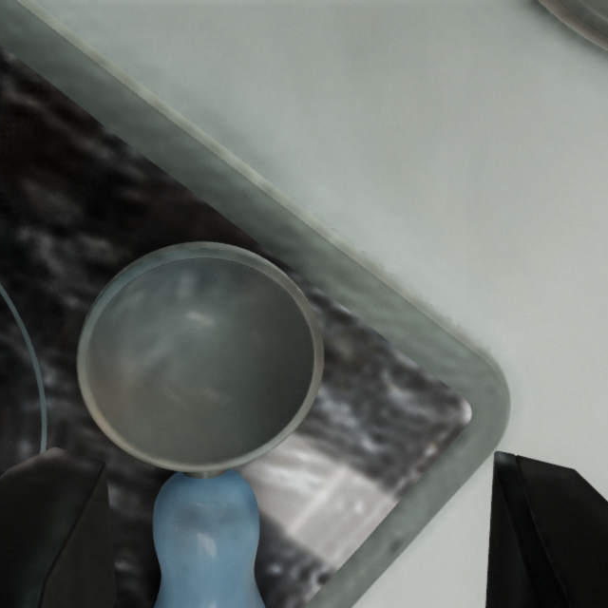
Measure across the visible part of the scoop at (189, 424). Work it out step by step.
Actual span ≈ 3.2 cm
Edges: (97, 424), (300, 424)
Span in the image = 300 - 97 = 203 px
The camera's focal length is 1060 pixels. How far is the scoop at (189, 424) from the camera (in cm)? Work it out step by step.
Depth = focal length · actual span / span in the image = 1060 · 3.2 / 203 = 16.7 cm
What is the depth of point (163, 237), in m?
0.175
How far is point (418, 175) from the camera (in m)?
0.176
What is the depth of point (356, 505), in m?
0.189
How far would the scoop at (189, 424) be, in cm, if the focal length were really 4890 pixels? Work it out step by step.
Depth = focal length · actual span / span in the image = 4890 · 3.2 / 203 = 77.1 cm
